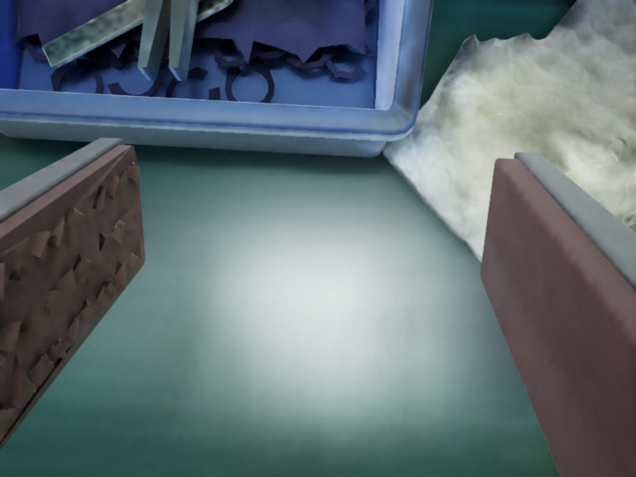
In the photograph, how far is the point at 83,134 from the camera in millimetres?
183

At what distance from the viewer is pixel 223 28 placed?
0.184 metres

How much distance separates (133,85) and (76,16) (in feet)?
0.084

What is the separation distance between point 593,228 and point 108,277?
61mm

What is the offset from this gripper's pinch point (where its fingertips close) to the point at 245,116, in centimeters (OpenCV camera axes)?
(-1.7, -2.6, 5.9)

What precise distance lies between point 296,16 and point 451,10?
53mm

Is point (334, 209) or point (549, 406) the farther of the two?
point (334, 209)

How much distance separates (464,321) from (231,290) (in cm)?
7.0

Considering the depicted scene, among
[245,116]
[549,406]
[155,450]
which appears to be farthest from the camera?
[155,450]

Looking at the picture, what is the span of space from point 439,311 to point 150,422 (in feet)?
0.296

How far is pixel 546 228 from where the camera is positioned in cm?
6.5

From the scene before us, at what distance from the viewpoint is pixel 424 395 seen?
0.593 ft

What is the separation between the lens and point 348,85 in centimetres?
19.3

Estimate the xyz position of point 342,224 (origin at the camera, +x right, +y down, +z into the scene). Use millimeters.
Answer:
(7, -4, 189)

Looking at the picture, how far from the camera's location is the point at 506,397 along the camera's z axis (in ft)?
0.594

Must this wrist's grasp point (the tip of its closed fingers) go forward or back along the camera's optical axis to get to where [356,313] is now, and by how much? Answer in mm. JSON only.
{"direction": "forward", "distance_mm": 90}

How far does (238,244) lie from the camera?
0.188 m

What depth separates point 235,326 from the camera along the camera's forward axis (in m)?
0.184

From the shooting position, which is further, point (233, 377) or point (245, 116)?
point (233, 377)

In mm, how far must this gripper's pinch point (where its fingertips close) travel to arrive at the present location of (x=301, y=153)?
100

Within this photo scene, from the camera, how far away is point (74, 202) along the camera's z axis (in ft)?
0.240

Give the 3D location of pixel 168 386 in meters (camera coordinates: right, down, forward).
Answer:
(-0.044, 0.043, 0.181)

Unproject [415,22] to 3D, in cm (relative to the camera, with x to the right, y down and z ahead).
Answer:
(2.3, -5.0, 14.4)

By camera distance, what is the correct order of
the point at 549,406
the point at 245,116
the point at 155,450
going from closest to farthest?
1. the point at 549,406
2. the point at 245,116
3. the point at 155,450

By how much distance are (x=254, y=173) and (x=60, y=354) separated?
0.126 metres

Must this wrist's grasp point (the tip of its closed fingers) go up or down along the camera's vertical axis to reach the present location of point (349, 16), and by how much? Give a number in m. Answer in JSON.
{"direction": "up", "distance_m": 0.061}

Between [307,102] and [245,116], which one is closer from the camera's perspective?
[245,116]
